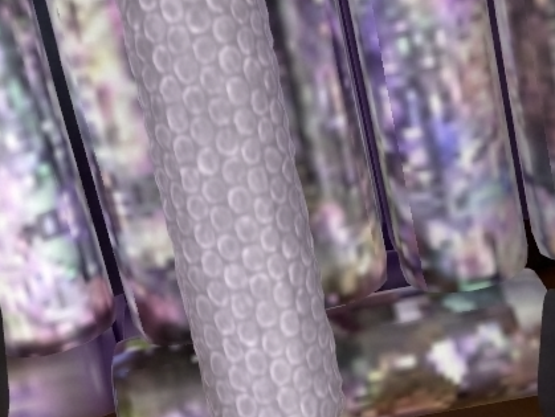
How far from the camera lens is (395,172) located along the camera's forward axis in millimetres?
498

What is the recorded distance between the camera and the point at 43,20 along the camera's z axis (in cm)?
52.1

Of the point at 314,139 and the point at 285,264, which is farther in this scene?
the point at 314,139

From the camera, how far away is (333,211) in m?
0.484

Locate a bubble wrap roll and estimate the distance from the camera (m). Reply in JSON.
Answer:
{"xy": [232, 85], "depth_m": 0.409}

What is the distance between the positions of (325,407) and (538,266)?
40.2 cm

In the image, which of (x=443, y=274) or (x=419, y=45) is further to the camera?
(x=443, y=274)

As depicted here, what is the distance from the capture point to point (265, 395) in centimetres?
43.0

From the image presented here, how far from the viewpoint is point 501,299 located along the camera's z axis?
0.514 metres

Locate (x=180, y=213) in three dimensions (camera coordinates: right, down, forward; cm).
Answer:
(-4.3, 0.2, 42.4)

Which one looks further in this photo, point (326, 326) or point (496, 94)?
point (496, 94)

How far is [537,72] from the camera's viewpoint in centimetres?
48.2

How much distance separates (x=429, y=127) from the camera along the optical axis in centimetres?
47.7

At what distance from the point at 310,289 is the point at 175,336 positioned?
0.095m

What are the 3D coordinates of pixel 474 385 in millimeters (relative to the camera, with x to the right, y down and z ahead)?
(105, 95, 511)

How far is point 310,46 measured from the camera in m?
0.465

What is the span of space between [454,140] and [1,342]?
0.359 meters

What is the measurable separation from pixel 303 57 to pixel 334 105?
3.0 cm
